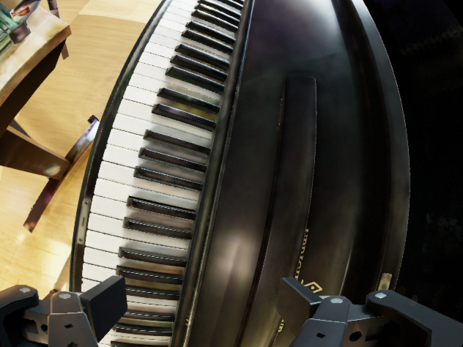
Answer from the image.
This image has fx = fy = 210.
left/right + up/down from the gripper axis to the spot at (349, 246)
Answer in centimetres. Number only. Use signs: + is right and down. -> (13.7, -1.1)
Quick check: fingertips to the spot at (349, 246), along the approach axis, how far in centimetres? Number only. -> 4.6
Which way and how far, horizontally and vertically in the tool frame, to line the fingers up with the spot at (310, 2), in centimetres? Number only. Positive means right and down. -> (17.8, -39.0)
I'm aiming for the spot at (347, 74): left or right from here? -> right
